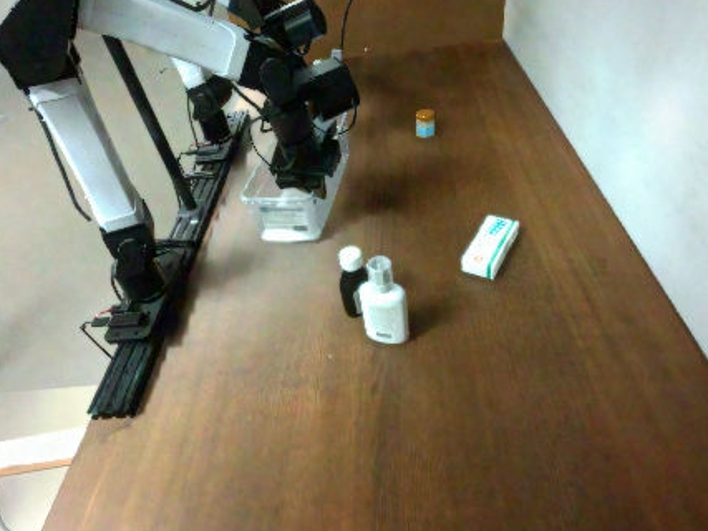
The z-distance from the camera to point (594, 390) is 585 millimeters.
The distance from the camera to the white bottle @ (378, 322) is 650 millimeters.
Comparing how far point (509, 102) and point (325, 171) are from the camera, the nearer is point (325, 171).
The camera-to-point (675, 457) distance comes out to 516 millimeters.
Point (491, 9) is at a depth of 1429 millimeters.
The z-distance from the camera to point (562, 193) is 880 millimeters.
